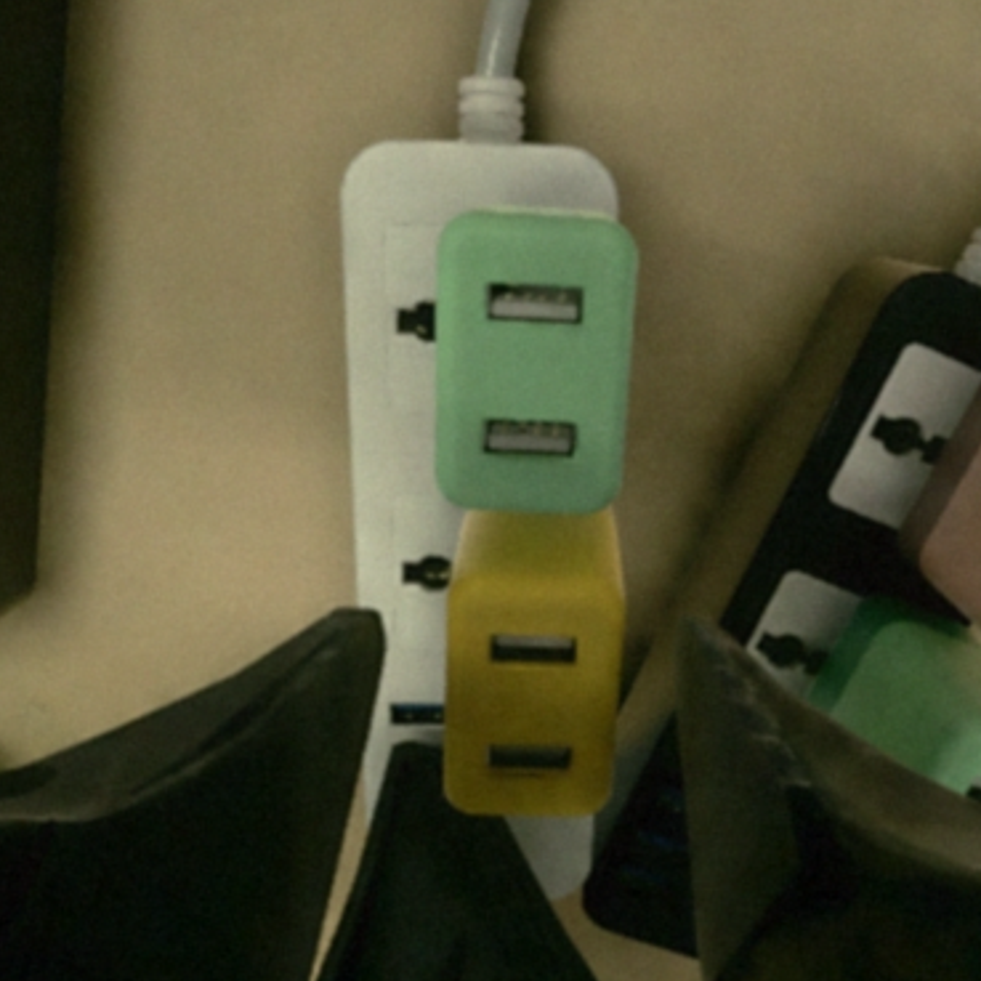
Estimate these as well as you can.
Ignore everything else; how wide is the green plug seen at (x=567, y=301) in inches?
1.0
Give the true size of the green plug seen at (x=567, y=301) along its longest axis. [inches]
1.6
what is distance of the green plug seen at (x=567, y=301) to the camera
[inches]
4.6
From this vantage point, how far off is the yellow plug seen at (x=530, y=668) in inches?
4.9
